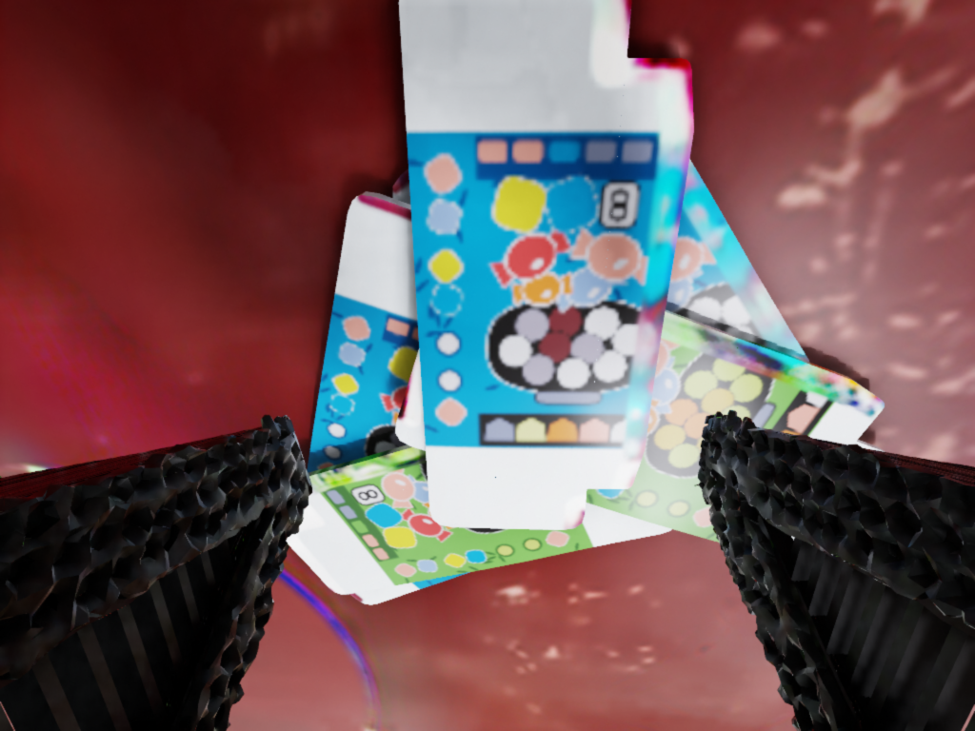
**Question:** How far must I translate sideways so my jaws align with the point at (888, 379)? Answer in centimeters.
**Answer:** Estimate: 10.1 centimeters to the right.

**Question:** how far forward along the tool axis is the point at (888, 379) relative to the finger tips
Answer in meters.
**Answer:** 0.038 meters ahead.

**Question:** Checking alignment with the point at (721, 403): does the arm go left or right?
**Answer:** Confirmed: right.

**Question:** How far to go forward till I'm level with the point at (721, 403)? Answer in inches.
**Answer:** About 1.4 inches, forward only.

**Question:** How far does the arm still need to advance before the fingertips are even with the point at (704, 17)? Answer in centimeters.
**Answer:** Something like 3.2 centimeters.

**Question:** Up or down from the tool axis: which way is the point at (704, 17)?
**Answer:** It's up in the gripper's frame.

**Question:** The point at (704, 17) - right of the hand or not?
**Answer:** Yes

